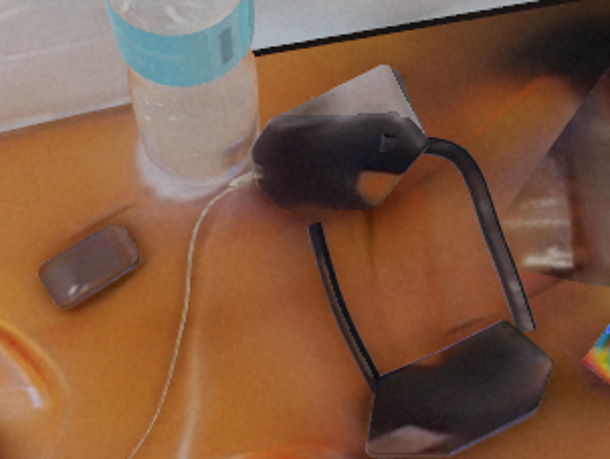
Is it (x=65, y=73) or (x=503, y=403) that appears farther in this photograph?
(x=65, y=73)

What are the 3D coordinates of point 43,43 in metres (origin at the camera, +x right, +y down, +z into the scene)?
(-0.195, -0.138, 0.891)

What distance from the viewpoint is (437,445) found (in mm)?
855

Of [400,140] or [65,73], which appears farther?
[65,73]

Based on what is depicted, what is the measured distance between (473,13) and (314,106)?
193 mm

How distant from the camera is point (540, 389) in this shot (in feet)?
2.817

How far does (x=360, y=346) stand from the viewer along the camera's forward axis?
0.870m

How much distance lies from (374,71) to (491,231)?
0.151 meters

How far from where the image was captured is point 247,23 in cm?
76.5

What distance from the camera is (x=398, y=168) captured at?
34.50 inches

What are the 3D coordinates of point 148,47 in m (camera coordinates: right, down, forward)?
(-0.096, -0.112, 0.742)

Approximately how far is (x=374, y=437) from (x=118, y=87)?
0.336 meters

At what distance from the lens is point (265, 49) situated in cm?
100.1

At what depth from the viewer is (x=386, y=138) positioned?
857 mm

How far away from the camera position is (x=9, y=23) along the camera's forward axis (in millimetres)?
865

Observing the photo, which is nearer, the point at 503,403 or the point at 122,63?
the point at 503,403

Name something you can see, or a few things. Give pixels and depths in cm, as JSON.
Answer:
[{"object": "clear plastic bag", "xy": [564, 225], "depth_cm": 93.5}, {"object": "black headset", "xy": [370, 132], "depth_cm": 86.8}, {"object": "clear water bottle", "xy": [194, 94], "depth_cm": 79.9}]

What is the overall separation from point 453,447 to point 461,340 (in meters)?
0.073
